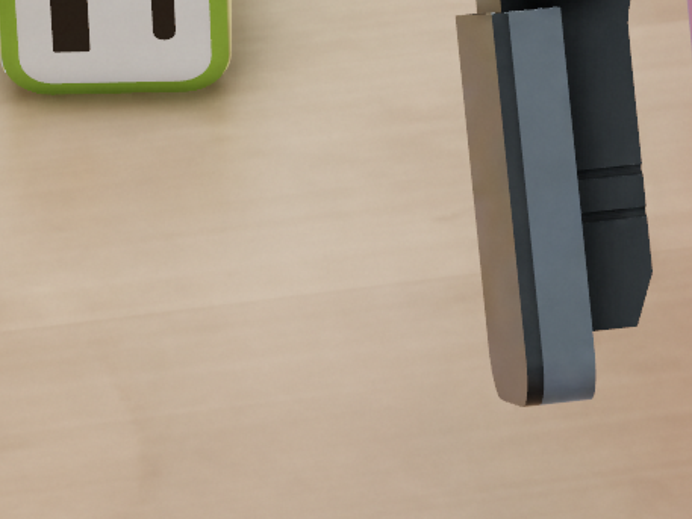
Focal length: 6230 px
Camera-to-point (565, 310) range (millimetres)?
587 millimeters.
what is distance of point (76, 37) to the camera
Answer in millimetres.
866 millimeters.
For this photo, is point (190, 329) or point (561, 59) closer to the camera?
Point (561, 59).
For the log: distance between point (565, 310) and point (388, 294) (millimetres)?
256 millimeters.
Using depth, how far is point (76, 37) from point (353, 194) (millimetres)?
45 millimeters.
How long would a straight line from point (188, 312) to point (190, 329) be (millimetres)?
3 millimeters.
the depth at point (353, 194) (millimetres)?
858 millimeters.
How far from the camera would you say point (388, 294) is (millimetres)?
843 millimeters.
